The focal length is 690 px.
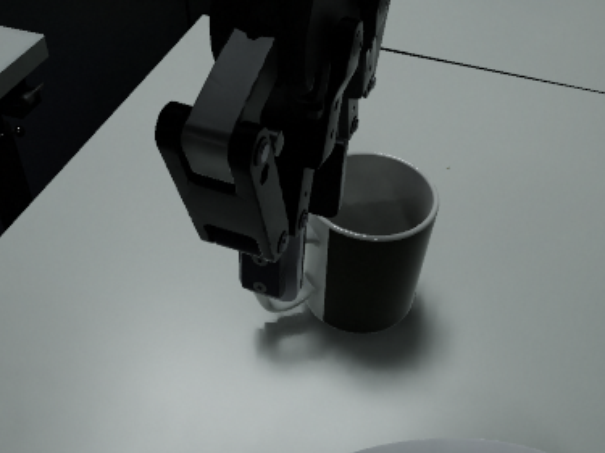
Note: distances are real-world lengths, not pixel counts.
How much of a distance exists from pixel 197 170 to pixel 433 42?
2.238ft

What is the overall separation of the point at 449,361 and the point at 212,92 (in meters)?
0.356

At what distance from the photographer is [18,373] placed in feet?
1.485

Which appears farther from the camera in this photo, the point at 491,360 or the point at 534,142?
the point at 534,142

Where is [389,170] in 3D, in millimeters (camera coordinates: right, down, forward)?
(61, -39, 479)

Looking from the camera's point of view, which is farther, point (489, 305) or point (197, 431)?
point (489, 305)

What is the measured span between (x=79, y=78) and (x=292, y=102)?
6.596 feet

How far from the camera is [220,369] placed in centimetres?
45.9

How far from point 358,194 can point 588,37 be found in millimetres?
492

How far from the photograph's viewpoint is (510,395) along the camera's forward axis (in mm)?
452

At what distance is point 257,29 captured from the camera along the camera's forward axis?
0.533 ft

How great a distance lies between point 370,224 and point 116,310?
0.193 metres

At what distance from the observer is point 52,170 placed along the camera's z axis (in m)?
1.740

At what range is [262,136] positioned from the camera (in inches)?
6.09

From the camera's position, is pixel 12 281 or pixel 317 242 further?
pixel 12 281

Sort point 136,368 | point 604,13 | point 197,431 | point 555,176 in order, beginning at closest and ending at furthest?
1. point 197,431
2. point 136,368
3. point 555,176
4. point 604,13

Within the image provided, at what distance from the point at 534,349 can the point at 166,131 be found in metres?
0.394

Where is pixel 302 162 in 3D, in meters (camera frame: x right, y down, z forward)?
(0.000, -0.019, 0.199)

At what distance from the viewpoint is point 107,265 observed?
523 millimetres

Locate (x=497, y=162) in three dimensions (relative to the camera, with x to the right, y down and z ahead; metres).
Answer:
(0.182, -0.060, 0.635)

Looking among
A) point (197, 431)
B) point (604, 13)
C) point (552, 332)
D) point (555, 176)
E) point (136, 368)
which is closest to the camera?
point (197, 431)

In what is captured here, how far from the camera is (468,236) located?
1.841ft

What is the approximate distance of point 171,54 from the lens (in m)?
0.749
